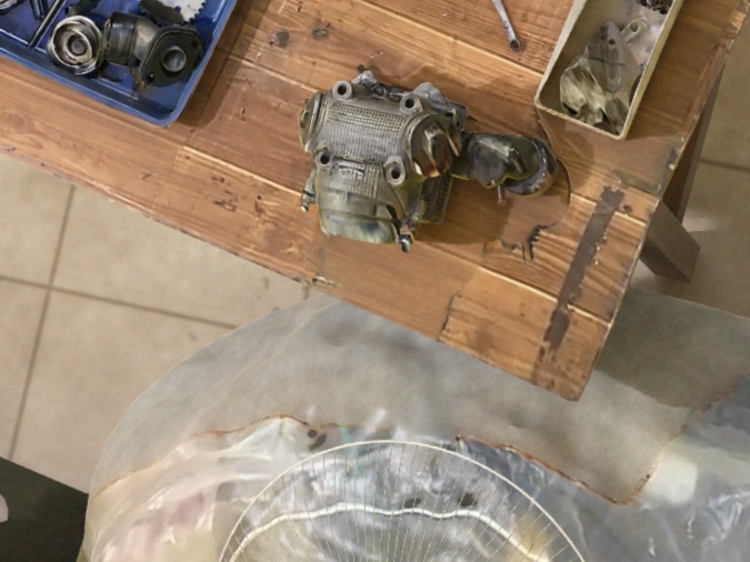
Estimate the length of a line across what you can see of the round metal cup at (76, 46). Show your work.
Actual size ≈ 5.6 cm
Edges: (66, 70), (90, 19)
Size in the image = √((90 - 66)² + (70 - 19)²) = 56 px
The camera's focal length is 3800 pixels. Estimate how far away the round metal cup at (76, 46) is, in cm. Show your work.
Depth = focal length · actual size / size in the image = 3800 · 5.6 / 56 = 380.0 cm
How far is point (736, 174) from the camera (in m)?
4.343
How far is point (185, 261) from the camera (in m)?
4.415
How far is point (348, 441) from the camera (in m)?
3.763
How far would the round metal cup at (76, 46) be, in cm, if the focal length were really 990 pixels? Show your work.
Depth = focal length · actual size / size in the image = 990 · 5.6 / 56 = 99.0 cm
